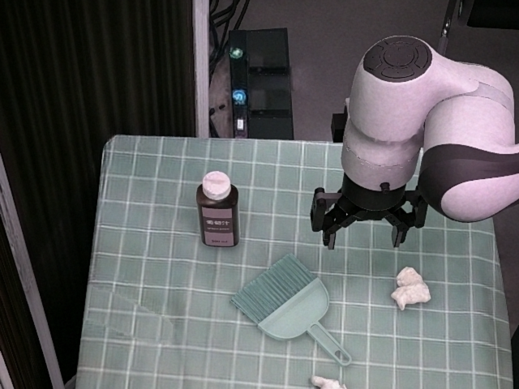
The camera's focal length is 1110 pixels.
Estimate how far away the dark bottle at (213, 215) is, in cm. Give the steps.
True size ≈ 6.1 cm
Edge pixels: (197, 215), (239, 215)
Size in pixels = 239 - 197 = 42 px
Distance = focal length * true size / size in pixels = 1110 * 6.1 / 42 = 161.2 cm
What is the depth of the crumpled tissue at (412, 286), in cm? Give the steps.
True size ≈ 5.3 cm
Edge pixels: (394, 298), (422, 280)
Size in pixels = sqrt((422 - 394)^2 + (298 - 280)^2) = 33 px
Distance = focal length * true size / size in pixels = 1110 * 5.3 / 33 = 178.3 cm
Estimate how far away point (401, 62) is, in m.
1.150
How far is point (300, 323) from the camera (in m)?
1.639
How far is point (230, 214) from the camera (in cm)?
162.3
